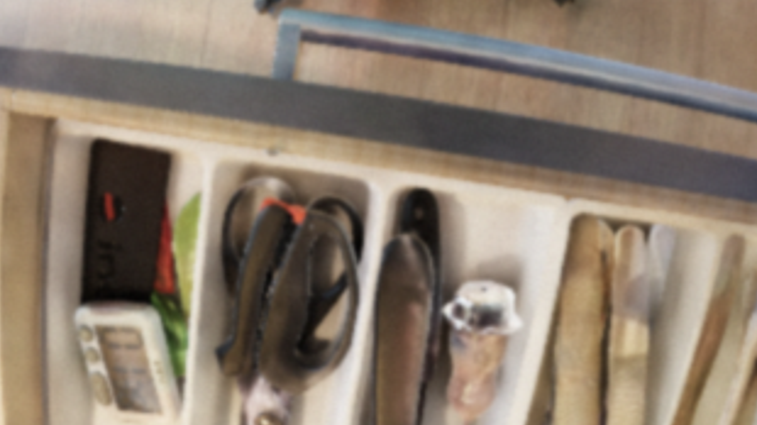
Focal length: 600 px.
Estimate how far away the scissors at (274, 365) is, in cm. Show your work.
Real size ~ 6.4 cm
Endpoints: (215, 348), (322, 380)
Apparent size = sqrt((322 - 215)**2 + (380 - 348)**2) = 112 px
Depth = focal length * real size / apparent size = 600 * 6.4 / 112 = 34.3 cm
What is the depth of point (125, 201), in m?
0.347
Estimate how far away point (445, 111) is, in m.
0.231
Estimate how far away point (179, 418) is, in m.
0.365
